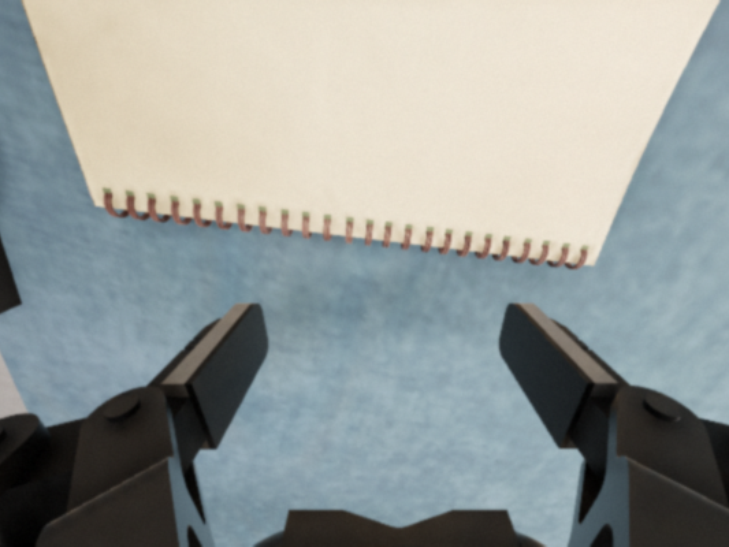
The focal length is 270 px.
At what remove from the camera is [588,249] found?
0.361 ft

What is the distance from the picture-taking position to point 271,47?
0.281 ft

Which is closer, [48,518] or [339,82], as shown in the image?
[48,518]

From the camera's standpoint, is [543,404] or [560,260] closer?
[543,404]

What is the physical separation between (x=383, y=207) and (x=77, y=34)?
109 millimetres

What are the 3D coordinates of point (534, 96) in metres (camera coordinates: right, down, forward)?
(0.058, -0.060, 0.088)

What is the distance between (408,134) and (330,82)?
3.1 centimetres

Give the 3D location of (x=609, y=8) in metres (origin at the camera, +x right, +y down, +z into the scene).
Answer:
(0.074, -0.080, 0.077)

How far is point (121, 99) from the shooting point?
0.094m

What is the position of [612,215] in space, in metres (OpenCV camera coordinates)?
(0.101, -0.023, 0.104)

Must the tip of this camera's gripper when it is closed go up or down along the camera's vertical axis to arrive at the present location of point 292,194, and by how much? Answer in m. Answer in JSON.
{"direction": "up", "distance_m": 0.047}

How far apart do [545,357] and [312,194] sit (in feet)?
0.307

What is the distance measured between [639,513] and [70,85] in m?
0.170

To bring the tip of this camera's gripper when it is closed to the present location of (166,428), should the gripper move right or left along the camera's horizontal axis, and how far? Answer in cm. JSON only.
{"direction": "left", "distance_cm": 4.2}

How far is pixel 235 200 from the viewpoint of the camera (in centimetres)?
10.7

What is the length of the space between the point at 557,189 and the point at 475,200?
0.031m

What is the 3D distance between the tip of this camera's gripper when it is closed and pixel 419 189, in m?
0.051

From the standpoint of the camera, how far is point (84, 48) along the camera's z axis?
8.8 centimetres

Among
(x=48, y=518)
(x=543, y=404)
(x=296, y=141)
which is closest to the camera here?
(x=48, y=518)

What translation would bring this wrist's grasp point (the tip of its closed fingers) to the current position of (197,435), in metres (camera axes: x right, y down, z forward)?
(-0.046, 0.021, -0.038)

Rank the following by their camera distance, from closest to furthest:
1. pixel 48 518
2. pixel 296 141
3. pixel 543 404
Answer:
1. pixel 48 518
2. pixel 543 404
3. pixel 296 141

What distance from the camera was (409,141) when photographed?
0.313ft

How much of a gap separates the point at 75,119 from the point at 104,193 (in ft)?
0.082

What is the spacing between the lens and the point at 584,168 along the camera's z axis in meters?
0.097

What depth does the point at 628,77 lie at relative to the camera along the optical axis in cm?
8.4

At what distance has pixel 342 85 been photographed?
89 mm
